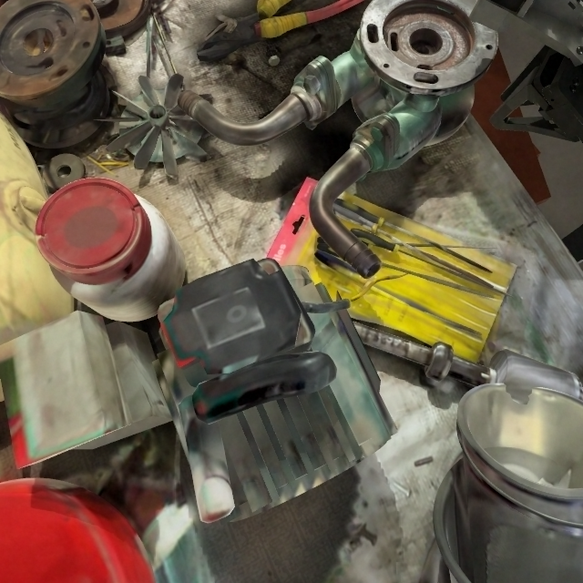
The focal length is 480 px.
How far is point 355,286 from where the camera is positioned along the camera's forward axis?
1.385 ft

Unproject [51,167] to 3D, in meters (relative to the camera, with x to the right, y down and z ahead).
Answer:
(-0.229, -0.119, 0.457)

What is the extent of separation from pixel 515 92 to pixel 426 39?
0.319 feet

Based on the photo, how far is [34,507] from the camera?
1.033ft

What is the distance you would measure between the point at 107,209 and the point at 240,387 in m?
0.174

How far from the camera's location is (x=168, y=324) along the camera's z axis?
10.18 inches

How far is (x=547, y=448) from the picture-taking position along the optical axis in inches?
14.02

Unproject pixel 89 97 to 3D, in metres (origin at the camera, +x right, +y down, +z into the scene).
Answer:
(-0.193, -0.185, 0.458)

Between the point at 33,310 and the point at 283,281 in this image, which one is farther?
the point at 33,310

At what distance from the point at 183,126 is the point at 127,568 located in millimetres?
374

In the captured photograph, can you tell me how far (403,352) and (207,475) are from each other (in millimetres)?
193

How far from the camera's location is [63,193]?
13.39 inches

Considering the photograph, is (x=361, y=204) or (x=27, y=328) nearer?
(x=27, y=328)

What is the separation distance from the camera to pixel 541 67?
1.207ft

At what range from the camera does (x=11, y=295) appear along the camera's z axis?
0.356 metres

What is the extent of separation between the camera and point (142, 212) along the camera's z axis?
336 millimetres

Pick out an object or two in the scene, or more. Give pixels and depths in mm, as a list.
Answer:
- grey box [63,398]: 304 mm
- fan impeller [148,124]: 454 mm
- green pump housing [436,63]: 419 mm
- finned electric motor [279,344]: 254 mm

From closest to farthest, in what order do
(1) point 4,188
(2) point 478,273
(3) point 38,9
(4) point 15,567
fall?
(4) point 15,567
(1) point 4,188
(2) point 478,273
(3) point 38,9
